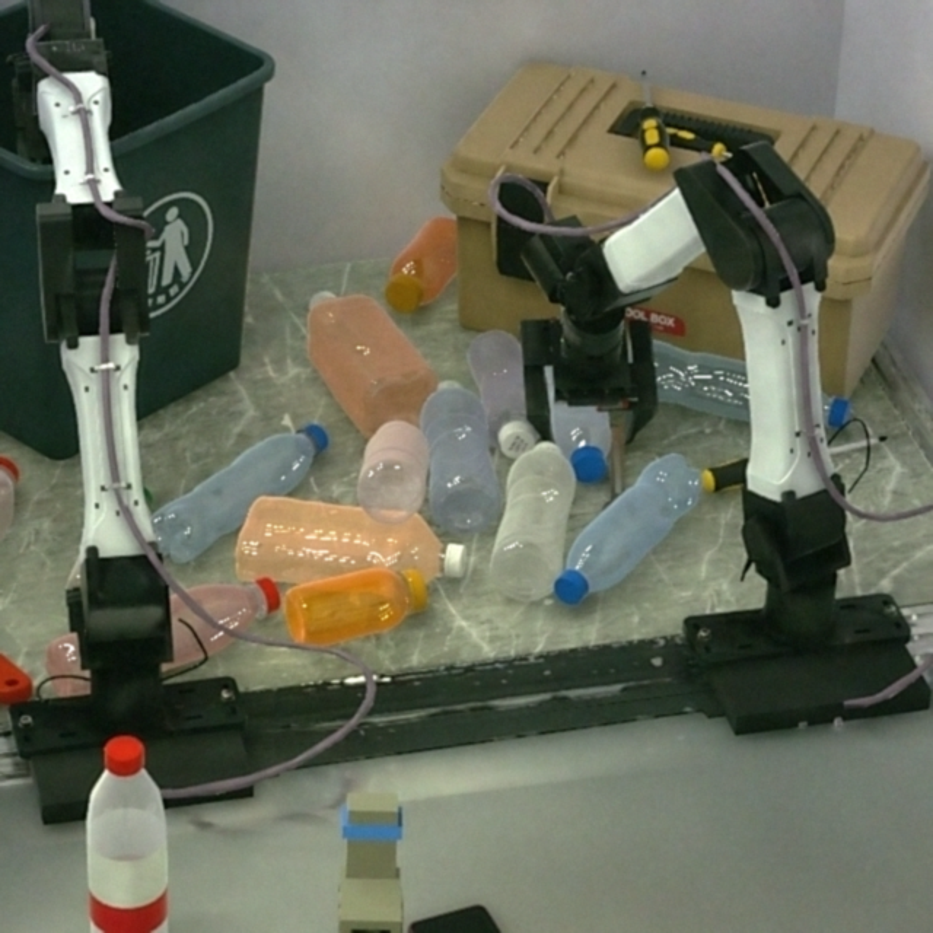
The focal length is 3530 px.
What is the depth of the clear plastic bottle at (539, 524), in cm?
330.6
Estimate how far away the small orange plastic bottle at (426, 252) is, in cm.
371.9
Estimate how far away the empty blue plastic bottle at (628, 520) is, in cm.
335.1
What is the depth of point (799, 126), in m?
3.585
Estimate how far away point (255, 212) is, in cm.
372.3
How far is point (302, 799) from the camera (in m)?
3.016
